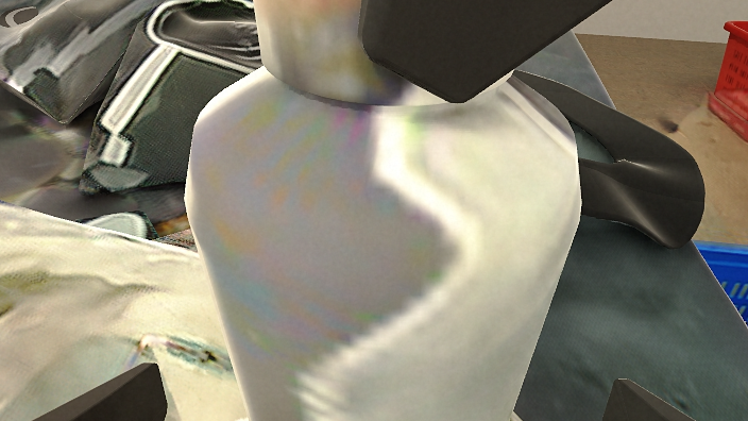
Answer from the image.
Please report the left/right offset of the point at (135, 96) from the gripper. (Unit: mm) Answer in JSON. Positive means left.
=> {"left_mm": 151}
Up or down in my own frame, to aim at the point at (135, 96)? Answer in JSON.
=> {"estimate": "up"}
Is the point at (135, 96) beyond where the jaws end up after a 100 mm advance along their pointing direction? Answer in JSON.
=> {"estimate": true}
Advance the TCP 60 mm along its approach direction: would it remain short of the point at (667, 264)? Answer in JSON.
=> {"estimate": true}
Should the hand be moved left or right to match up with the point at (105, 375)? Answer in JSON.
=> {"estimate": "left"}
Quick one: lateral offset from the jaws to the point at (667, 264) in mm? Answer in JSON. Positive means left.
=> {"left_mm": -150}
